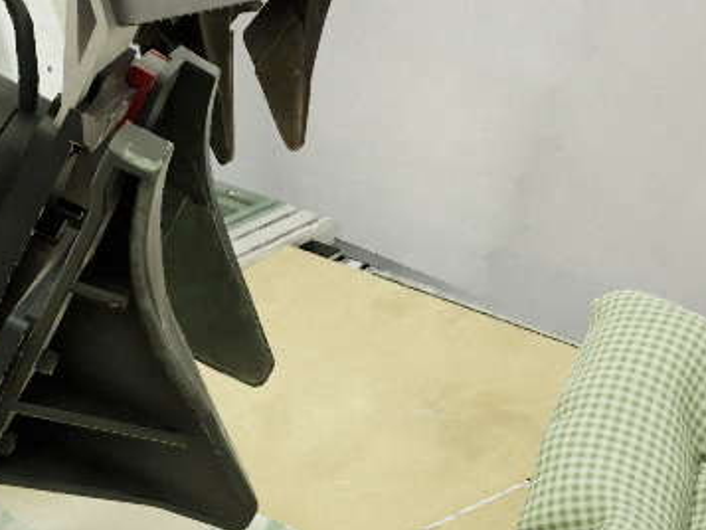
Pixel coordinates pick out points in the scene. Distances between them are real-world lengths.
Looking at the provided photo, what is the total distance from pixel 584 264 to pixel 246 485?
23.45 inches

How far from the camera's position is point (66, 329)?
0.25 metres

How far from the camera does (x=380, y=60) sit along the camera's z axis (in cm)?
87.9

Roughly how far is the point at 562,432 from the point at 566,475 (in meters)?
0.03

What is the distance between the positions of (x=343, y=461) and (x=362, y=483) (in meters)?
0.03

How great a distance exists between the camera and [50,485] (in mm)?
258

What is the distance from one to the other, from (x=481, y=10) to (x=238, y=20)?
0.29 metres

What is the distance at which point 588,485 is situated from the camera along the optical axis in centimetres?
45.1

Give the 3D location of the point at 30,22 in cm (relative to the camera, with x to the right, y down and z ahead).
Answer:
(-9.0, -6.8, 26.4)

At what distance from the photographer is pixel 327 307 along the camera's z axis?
0.82m

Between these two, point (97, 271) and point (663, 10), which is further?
point (663, 10)

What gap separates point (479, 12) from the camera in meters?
0.80

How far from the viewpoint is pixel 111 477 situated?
0.27 meters

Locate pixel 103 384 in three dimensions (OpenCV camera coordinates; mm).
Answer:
(-68, 33, 262)

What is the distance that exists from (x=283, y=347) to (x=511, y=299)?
24.1cm

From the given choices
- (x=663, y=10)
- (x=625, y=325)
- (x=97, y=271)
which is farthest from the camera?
(x=663, y=10)

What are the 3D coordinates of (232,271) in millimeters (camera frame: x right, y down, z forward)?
(-45, 2, 349)

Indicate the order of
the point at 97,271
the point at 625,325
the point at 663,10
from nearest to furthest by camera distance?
the point at 97,271 < the point at 625,325 < the point at 663,10

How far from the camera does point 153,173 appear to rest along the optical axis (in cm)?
22.0

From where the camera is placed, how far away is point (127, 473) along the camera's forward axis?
0.27 metres

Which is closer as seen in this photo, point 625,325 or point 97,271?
point 97,271

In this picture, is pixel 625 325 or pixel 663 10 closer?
pixel 625 325

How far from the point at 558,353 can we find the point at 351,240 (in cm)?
29.2
